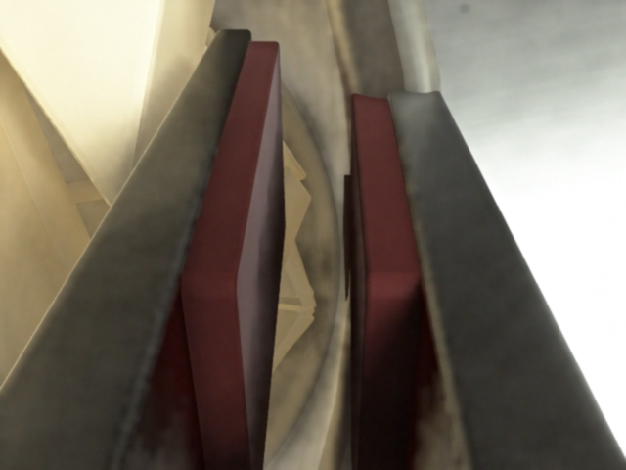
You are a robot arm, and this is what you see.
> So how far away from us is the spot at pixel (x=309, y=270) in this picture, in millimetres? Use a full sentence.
Seen from the camera, the spot at pixel (x=309, y=270) lies at a depth of 167 mm.
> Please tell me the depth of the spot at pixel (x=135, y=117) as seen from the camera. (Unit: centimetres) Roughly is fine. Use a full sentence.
Looking through the camera, the spot at pixel (x=135, y=117) is about 7 cm away.
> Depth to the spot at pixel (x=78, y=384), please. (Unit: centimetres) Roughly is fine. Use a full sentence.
The spot at pixel (x=78, y=384) sits 3 cm from the camera.
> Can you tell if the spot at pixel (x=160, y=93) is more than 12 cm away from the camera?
No
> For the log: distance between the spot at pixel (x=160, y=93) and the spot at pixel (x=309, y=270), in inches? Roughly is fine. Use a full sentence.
The spot at pixel (x=160, y=93) and the spot at pixel (x=309, y=270) are 4 in apart.
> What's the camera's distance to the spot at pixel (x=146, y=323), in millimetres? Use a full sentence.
From the viewpoint of this photo, the spot at pixel (x=146, y=323) is 33 mm away.
